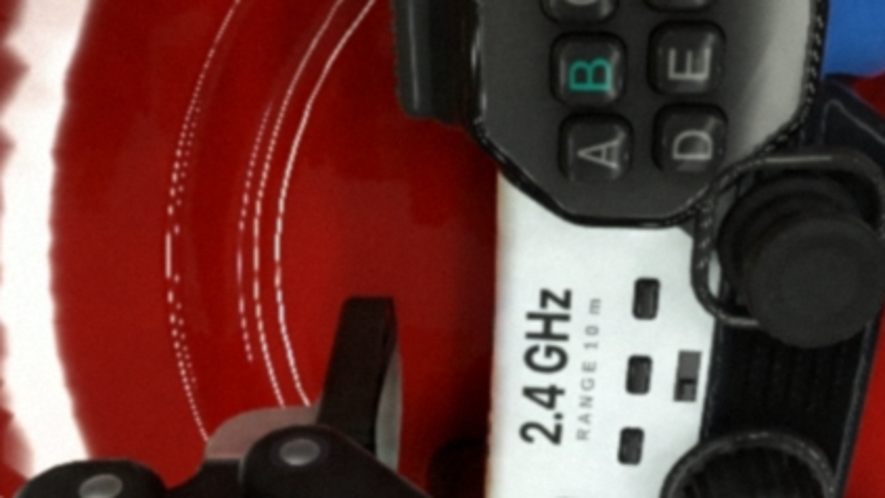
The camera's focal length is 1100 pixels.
tell me up or down in the wrist image to point at the surface at <166, 109>

Move the hand up.

Lateral offset, tool tip to the surface at <1, 241>?

About 10.7 cm left.

How should I move, left or right, to get my gripper in line with the surface at <166, 109>?

Left, judging by the image.

Project the fingertip-to-surface at <166, 109> vector onto the approach axis: how long is it?

1.8 cm more.

How far must the end effector move forward until its tips are level with the surface at <1, 241>?

Approx. 1.1 cm.

How far is the surface at <1, 241> from the tool's pointing line, up or down, in the wrist camera image?

Move 0.8 cm up.

